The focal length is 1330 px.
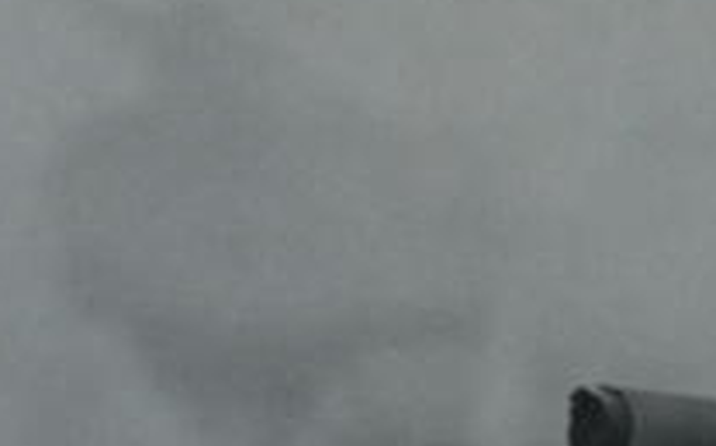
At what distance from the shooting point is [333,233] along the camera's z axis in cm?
16.2

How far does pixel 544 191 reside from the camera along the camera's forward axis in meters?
0.157

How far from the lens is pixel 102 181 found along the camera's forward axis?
162mm

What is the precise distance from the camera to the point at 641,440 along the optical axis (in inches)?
4.26

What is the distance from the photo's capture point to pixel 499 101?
15.2cm

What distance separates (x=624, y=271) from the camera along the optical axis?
16.0cm

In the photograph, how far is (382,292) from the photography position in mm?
165

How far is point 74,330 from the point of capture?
172mm

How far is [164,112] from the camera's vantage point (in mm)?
157
